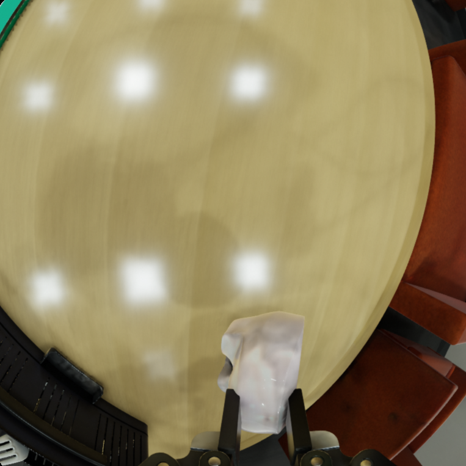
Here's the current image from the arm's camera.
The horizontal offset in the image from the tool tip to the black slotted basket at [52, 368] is 8.7 inches left.
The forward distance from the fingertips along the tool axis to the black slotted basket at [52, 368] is 1.5 inches.
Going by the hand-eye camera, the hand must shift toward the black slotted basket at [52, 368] down.
